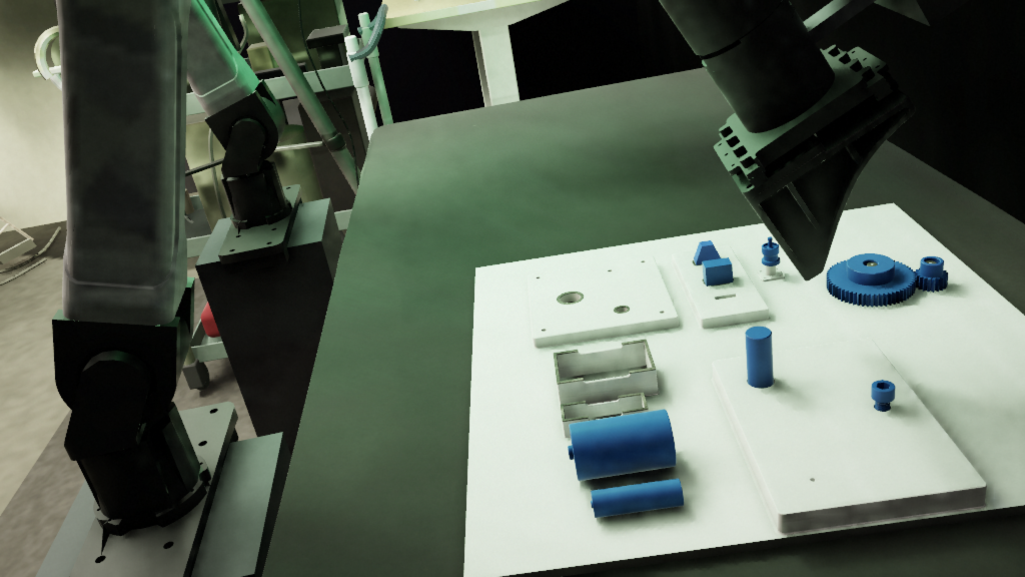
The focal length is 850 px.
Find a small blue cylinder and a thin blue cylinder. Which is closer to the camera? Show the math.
Small blue cylinder: pixel (762, 360), depth ≈ 52.4 cm
Thin blue cylinder: pixel (641, 497), depth ≈ 46.4 cm
Compare the depths: 46.4 < 52.4
Closer to the camera: thin blue cylinder
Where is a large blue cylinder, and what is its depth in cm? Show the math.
Position in the image: (647, 447)
Endpoints: (568, 453), (673, 437)
Span in pixels = √((673 - 568)² + (453 - 437)²) = 106 px
True span ≈ 6.1 cm
Depth = focal length · true span / span in pixels = 850 · 6.1 / 106 = 48.9 cm
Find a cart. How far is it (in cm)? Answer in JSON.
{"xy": [355, 47], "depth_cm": 188.9}
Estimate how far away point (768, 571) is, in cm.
43.0
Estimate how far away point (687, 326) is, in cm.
63.9
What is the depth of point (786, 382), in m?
0.53
